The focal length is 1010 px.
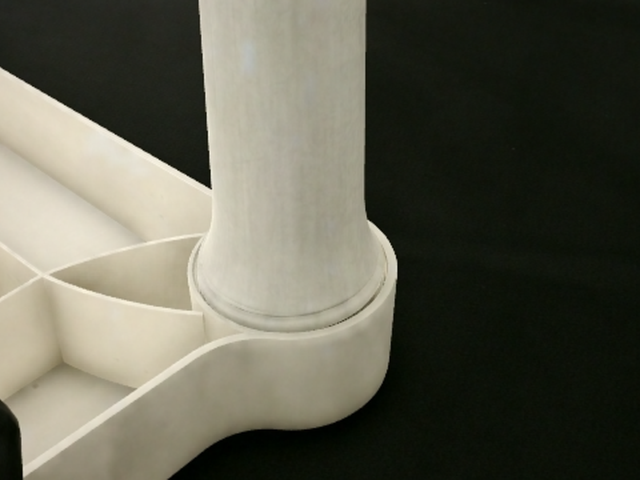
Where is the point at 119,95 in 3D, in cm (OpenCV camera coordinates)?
(-8.6, -6.2, 43.2)

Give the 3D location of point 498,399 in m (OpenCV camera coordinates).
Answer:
(0.053, 0.047, 0.300)

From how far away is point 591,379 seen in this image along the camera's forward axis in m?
0.306

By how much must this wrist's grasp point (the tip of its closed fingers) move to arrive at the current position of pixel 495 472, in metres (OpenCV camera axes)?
(0.041, 0.045, 0.182)

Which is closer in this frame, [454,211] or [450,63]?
[454,211]

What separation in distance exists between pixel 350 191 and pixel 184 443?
8.2 cm

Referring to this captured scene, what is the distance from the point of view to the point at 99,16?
48.6cm

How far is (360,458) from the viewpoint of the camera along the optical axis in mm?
284

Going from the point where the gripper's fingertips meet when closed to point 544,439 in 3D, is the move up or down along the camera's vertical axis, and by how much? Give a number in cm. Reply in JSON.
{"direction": "down", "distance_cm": 3.8}

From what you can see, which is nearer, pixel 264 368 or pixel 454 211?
pixel 264 368

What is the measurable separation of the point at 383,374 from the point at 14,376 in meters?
0.108

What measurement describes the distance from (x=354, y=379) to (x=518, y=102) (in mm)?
189

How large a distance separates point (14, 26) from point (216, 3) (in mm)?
292

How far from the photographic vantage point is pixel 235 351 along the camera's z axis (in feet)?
0.869

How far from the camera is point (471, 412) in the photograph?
29.6 cm

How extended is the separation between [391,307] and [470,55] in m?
0.207

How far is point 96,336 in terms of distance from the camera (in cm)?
29.0

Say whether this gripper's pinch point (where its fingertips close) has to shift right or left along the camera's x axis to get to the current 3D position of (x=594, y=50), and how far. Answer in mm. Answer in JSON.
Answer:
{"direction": "right", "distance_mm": 117}

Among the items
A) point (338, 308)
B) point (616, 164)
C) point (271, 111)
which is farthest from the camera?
point (616, 164)

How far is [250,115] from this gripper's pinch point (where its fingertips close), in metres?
0.145

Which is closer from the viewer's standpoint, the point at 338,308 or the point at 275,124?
the point at 275,124

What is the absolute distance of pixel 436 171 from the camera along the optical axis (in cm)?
38.8

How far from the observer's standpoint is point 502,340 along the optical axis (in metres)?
0.319

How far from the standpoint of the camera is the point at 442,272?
0.344 metres

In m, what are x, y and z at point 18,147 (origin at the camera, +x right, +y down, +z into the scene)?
(-0.116, -0.036, 0.389)

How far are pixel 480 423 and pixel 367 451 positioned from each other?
0.114ft

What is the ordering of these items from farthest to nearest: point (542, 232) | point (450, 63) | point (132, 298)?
point (450, 63)
point (542, 232)
point (132, 298)
